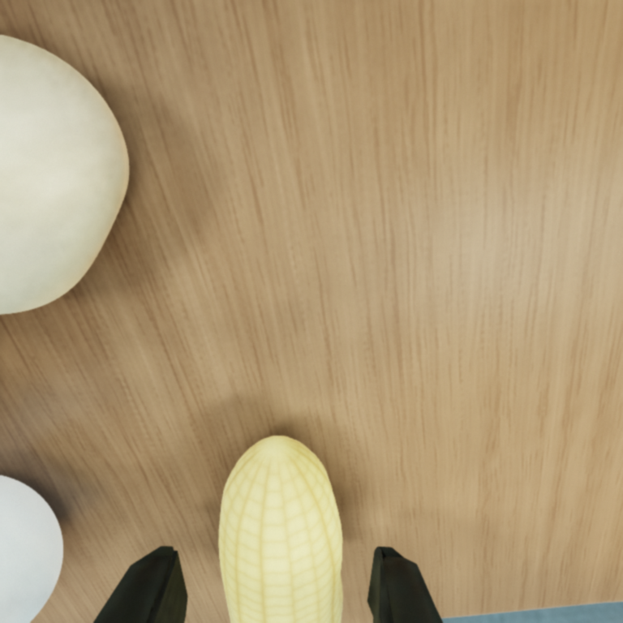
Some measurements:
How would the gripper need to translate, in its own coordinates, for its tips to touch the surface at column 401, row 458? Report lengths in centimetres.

right 3.7 cm, then up 2.8 cm, then forward 1.4 cm

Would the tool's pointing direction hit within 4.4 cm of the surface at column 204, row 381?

no

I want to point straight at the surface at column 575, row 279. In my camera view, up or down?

up

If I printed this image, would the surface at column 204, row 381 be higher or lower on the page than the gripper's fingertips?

higher

